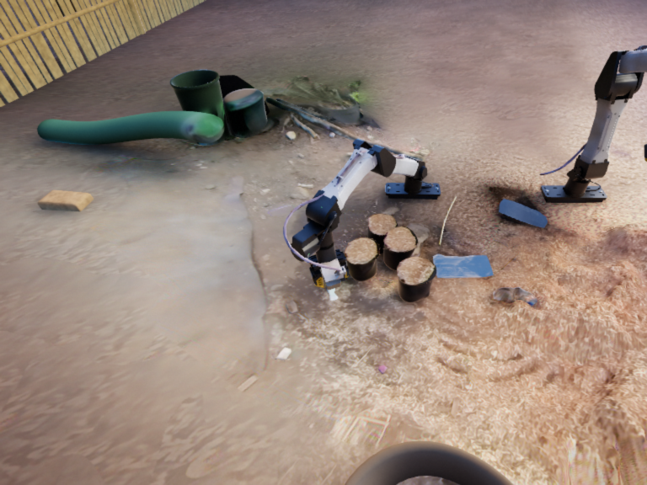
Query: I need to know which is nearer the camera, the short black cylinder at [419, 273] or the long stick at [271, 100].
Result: Depth-wise, of the short black cylinder at [419, 273] and the long stick at [271, 100], the nearer is the short black cylinder.
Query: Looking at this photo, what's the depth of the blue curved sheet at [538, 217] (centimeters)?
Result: From where the picture was taken, the blue curved sheet at [538, 217] is about 122.8 cm away.
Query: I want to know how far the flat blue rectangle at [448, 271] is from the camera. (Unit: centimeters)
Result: The estimated depth of the flat blue rectangle at [448, 271] from the camera is 109.7 cm.
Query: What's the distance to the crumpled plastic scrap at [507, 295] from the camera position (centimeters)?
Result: From the lens, the crumpled plastic scrap at [507, 295] is about 98.1 cm away.
